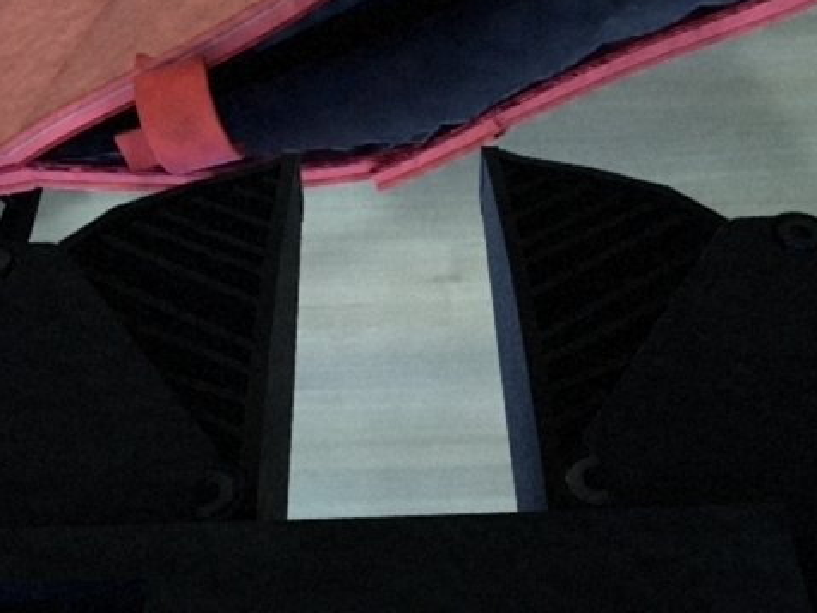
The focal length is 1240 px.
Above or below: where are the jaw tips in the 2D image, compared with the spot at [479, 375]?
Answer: above
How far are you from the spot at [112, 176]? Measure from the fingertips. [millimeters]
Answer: 68mm
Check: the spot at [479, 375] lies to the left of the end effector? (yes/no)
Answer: no
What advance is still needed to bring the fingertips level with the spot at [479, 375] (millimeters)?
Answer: 99mm
